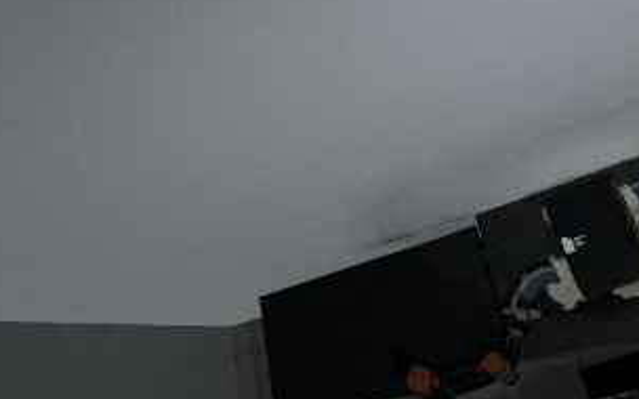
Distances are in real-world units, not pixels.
The straight-line distance between the point at x=625, y=208 and the point at x=606, y=234 is 0.4 feet.
The actual distance between the black closed laptop seen at x=610, y=225 and the point at x=415, y=381 is close to 2.9 feet.
The distance between the lens and the black closed laptop seen at x=610, y=225 is 7.0 feet.
From the viewpoint of this photo, the point at x=587, y=208 is 7.2 feet away.
distance from the point at x=505, y=379 to the point at x=572, y=253 is roughly 1.8 feet
The distance between the lens and the point at x=606, y=234 is 7.1 feet.
The point at x=415, y=381 appears at a camera distance of 6.8 feet.
The camera sees the point at x=625, y=208 at a depth of 7.0 feet.
